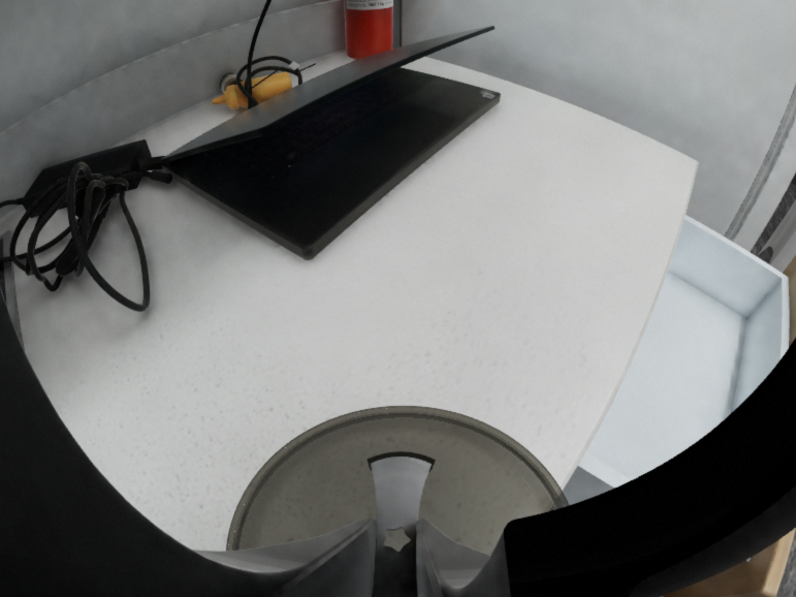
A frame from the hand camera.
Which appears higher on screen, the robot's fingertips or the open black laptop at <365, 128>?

the open black laptop at <365, 128>

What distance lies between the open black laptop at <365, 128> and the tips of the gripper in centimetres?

38.5 cm

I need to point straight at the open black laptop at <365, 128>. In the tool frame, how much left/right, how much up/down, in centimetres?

5.0 cm left / 14.1 cm up

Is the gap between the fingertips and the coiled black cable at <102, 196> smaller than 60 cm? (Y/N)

Y

